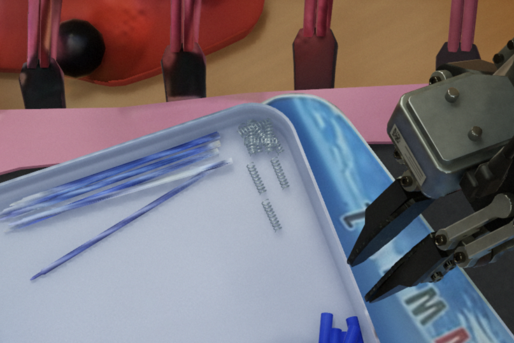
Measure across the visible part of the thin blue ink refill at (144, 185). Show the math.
Actual size ≈ 12.0 cm
Opposite edges: (8, 224), (232, 160)
Size in pixels = √((232 − 8)² + (224 − 160)²) = 233 px
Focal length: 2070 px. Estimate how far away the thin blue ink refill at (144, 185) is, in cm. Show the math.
Depth = focal length × actual size ÷ size in pixels = 2070 × 12.0 ÷ 233 = 106.6 cm
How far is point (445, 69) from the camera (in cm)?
93.2
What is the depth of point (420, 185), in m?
0.875
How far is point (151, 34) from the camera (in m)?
1.640
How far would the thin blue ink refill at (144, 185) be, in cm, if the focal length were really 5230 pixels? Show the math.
Depth = focal length × actual size ÷ size in pixels = 5230 × 12.0 ÷ 233 = 269.4 cm
